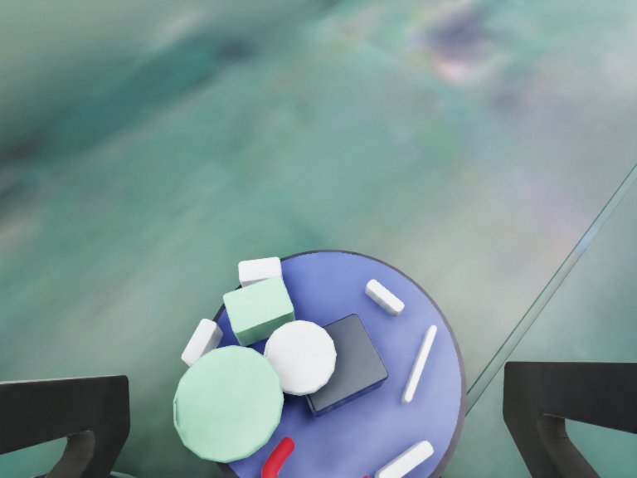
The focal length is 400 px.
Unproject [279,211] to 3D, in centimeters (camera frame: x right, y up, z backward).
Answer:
(-1.6, 1.1, -16.5)

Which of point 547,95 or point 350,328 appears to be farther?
point 547,95

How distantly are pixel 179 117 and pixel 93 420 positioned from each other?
14.8cm

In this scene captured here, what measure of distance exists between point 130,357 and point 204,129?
106mm

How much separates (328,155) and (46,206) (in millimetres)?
121

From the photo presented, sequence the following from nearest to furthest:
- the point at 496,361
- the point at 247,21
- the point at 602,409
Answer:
1. the point at 602,409
2. the point at 496,361
3. the point at 247,21

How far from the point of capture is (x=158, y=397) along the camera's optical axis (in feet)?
0.419

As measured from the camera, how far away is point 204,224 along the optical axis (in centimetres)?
16.1

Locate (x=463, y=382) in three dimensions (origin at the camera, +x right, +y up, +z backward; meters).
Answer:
(0.031, -0.030, -0.084)

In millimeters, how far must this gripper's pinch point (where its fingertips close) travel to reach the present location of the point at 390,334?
25

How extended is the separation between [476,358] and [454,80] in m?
0.144

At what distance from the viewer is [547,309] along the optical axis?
0.473ft

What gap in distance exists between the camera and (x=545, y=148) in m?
0.184

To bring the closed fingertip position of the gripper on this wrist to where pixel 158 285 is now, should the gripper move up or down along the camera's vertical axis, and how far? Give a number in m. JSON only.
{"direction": "up", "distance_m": 0.021}

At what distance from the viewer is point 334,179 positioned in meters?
0.174

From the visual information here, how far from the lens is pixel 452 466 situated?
0.119 metres

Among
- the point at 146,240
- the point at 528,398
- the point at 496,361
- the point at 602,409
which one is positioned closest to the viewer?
the point at 602,409

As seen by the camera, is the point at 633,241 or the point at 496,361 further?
the point at 633,241

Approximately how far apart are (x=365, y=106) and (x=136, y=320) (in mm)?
140

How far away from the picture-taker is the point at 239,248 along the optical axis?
0.156 meters

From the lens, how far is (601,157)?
0.598ft

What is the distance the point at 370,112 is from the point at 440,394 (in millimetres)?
147

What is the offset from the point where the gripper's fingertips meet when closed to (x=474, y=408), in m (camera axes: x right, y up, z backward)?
(0.050, -0.016, -0.032)

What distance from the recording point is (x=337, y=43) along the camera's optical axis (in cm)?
22.2

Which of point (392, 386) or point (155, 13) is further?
point (155, 13)

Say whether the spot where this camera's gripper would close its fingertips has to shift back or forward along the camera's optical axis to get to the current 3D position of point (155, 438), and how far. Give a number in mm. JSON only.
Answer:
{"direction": "forward", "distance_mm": 27}

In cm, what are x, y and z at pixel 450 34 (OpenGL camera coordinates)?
(7.6, 11.7, -22.8)
